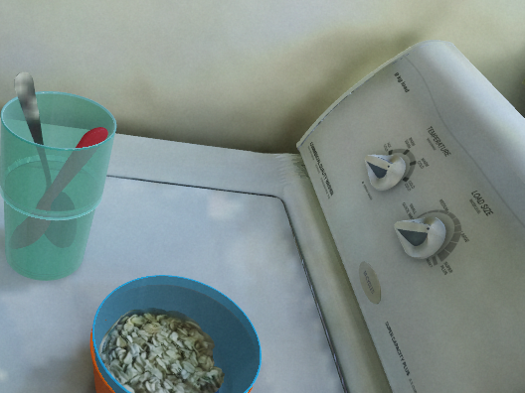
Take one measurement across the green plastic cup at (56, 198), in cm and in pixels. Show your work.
Physical size ~ 15.4 cm
Opposite edges: (55, 279), (58, 92)
Size in the image = sqrt((58 - 55)**2 + (279 - 92)**2) = 187 px
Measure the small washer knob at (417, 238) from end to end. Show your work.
Physical size ~ 3.7 cm
Opposite edges: (400, 241), (445, 234)
Size in the image = sqrt((445 - 400)**2 + (241 - 234)**2) = 46 px
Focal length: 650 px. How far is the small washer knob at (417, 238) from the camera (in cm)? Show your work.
Distance from the camera = focal length * physical size / size in the image = 650 * 3.7 / 46 = 52.3 cm
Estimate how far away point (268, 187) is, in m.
0.743
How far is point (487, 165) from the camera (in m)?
0.559
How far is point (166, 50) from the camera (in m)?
0.778
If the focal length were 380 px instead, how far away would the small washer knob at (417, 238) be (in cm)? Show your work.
Distance from the camera = focal length * physical size / size in the image = 380 * 3.7 / 46 = 30.6 cm
